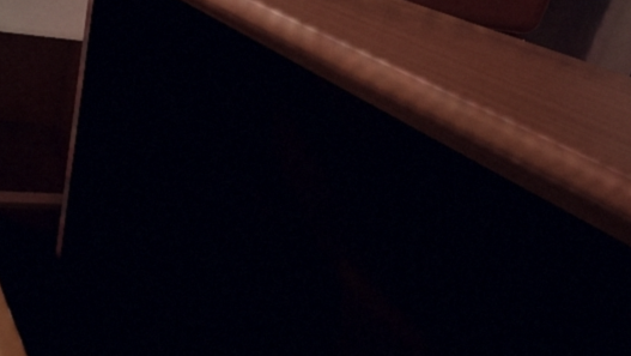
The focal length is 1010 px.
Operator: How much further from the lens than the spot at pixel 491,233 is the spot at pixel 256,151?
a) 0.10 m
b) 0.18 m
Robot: b
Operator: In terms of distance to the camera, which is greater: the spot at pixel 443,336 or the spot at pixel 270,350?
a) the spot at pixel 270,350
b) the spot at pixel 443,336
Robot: a
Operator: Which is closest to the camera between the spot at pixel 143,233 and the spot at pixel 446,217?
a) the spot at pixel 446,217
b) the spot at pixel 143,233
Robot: a
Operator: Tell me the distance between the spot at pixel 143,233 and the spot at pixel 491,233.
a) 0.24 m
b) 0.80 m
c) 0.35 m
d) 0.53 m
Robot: a
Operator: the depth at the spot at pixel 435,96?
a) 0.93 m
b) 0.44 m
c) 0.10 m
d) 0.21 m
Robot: d
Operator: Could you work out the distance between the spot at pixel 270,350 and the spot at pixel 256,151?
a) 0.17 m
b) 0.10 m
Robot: b
